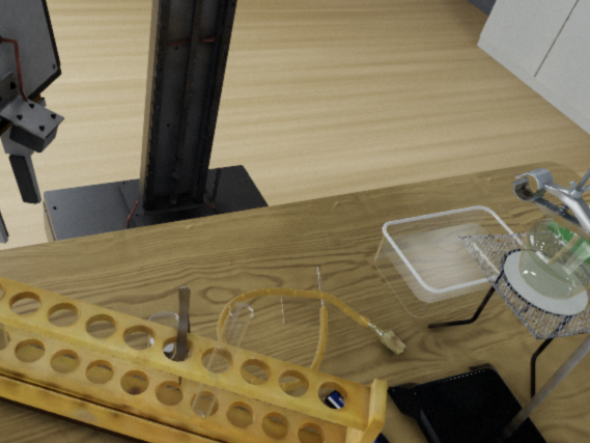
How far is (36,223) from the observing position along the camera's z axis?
174.6cm

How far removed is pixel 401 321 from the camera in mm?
798

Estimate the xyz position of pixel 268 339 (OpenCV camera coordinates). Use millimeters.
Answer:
(-33, 144, 725)

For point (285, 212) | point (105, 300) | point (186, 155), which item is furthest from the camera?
point (186, 155)

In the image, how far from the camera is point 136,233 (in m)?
0.80

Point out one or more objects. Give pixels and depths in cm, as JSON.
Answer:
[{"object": "clear glass test tube", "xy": [236, 312], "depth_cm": 51.1}, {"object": "grey wire gauze mesh", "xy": [549, 303], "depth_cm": 67.6}, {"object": "black lab stand", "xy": [459, 435], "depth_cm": 66.7}, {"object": "metal utensil", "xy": [181, 347], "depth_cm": 54.7}]

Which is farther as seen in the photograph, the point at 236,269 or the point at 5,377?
the point at 236,269

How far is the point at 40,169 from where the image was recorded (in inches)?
75.43

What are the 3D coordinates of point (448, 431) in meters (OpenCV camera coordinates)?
(0.169, 0.231, 0.667)

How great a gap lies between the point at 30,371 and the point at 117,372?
3.22 inches

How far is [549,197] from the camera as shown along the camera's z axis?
109.5 centimetres

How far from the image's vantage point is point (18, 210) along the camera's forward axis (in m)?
1.77

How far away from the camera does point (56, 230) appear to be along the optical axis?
1.25 m

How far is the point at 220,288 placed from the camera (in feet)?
2.51

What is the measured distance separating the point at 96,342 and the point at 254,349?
0.776 ft

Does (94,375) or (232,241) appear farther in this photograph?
(232,241)

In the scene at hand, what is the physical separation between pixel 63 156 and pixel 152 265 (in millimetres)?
1391

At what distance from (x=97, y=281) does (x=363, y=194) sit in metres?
0.45
